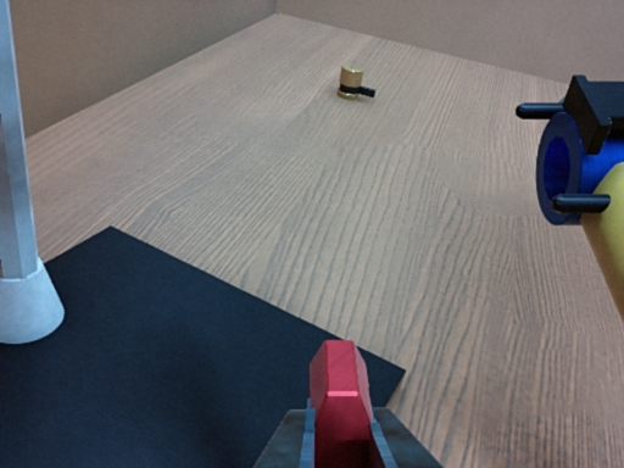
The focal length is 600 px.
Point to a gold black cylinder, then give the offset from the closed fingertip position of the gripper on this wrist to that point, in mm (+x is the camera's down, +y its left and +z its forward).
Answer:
(354, 88), offset (-206, -49, 671)

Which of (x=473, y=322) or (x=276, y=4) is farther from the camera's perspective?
(x=276, y=4)

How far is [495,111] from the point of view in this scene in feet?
2.641

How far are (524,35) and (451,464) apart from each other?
81.4 centimetres

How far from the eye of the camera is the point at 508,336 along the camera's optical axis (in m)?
0.417

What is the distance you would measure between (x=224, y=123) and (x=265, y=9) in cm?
45.6

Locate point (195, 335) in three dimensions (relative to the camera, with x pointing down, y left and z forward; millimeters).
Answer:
(59, 68, 350)

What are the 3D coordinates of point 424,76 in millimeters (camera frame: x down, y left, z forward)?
(-233, -167, 886)

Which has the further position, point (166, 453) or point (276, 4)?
point (276, 4)

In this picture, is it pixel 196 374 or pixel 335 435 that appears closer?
pixel 335 435

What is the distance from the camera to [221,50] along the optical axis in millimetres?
836

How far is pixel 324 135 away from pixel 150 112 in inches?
7.32

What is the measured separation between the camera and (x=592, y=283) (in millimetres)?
491

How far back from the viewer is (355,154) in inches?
24.58

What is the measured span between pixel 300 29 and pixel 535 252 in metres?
0.627

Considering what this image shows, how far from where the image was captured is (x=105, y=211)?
1.530 ft

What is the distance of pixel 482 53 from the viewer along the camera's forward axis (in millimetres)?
986

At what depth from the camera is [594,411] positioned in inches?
14.58
